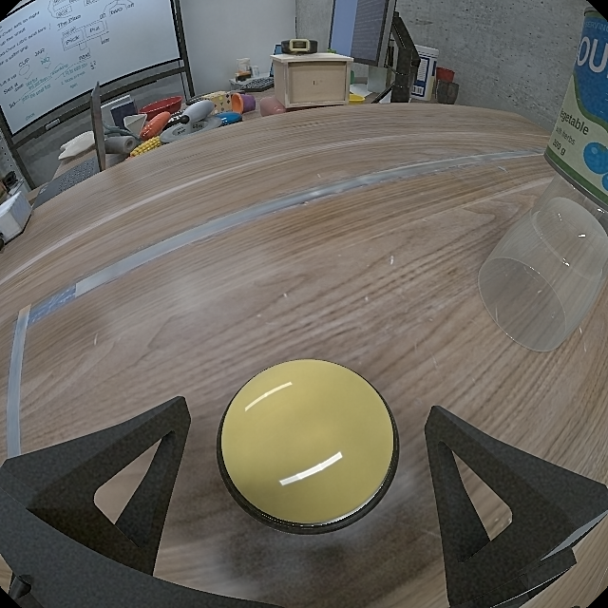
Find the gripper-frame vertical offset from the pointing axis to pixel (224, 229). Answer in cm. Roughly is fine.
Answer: up: 5cm
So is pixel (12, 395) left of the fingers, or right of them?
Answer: left
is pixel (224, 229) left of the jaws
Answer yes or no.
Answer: yes
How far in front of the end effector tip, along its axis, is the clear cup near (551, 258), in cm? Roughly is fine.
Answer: about 5cm
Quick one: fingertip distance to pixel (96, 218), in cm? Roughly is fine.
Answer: about 32cm
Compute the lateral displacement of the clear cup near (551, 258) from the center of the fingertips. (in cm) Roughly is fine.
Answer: right: 14cm
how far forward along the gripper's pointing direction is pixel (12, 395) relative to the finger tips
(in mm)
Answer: about 6mm
